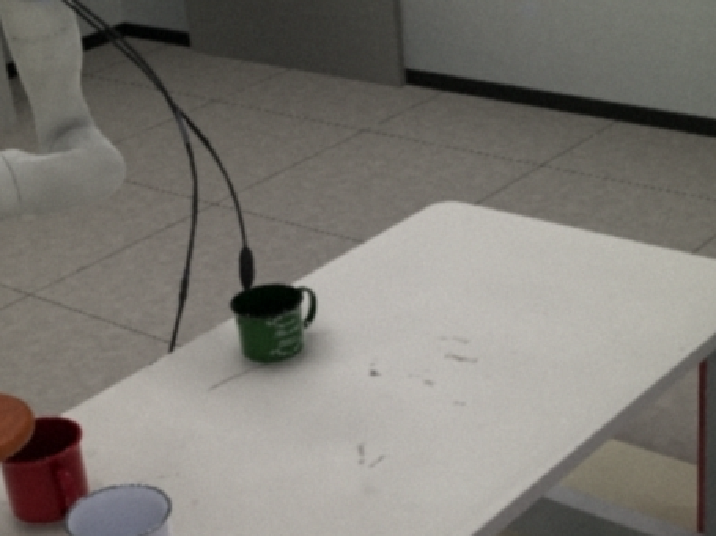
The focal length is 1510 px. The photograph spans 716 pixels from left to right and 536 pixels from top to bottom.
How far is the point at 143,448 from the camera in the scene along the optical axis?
1818 mm

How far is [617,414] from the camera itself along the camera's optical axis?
1785 millimetres

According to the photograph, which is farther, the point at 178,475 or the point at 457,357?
the point at 457,357

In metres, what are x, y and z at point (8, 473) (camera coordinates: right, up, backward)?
(-0.385, -0.227, -1.665)

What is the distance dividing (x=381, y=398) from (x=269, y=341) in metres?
0.18

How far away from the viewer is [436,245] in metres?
2.28

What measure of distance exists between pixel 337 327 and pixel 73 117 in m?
0.47

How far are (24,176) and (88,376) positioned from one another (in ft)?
4.13

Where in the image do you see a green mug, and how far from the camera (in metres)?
(271,337), 1.963 metres

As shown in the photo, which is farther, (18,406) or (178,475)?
(178,475)

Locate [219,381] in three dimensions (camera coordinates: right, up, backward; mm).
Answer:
(-179, -147, -1954)

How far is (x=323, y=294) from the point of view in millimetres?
2160

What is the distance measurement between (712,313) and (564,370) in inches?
9.57

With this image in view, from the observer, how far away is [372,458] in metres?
1.75

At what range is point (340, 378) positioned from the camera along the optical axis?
6.335 feet

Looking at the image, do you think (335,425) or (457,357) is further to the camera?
(457,357)

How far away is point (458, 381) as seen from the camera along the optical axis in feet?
6.21

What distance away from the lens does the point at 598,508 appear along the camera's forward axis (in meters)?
2.42
